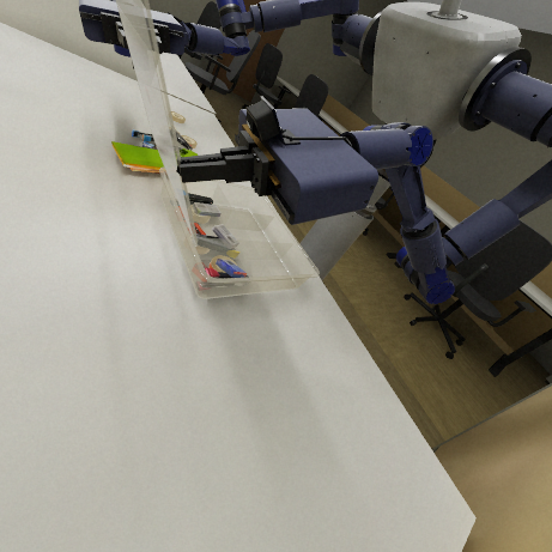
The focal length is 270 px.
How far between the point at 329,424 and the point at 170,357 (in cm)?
23.5

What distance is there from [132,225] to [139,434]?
1.026 feet

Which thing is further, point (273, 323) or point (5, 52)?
point (5, 52)

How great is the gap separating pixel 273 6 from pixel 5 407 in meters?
1.036

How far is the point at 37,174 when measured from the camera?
45.0 centimetres

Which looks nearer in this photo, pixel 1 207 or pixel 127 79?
pixel 1 207

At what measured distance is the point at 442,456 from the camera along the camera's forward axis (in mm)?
959

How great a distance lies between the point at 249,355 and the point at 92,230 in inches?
11.79

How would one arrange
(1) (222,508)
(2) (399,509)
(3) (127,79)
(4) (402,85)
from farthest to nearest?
(3) (127,79)
(4) (402,85)
(2) (399,509)
(1) (222,508)

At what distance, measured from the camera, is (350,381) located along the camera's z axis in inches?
18.86

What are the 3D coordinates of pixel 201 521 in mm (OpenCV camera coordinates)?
(-59, 209, 287)

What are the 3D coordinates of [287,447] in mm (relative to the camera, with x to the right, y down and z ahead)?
(23, 195, 363)

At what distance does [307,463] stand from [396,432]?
7.24 inches

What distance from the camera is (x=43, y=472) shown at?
263mm

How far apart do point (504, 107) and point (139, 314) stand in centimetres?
74.3

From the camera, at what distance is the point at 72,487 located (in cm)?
26.5

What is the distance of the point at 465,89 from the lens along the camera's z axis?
1.609ft

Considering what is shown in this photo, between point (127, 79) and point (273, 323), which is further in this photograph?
point (127, 79)

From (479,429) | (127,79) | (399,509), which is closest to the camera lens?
(399,509)

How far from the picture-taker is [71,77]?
2.336 ft

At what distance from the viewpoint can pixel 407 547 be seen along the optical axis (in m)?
0.354

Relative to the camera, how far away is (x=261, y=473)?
333mm

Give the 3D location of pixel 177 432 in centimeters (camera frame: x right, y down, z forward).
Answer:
(-9.4, 15.2, 32.1)
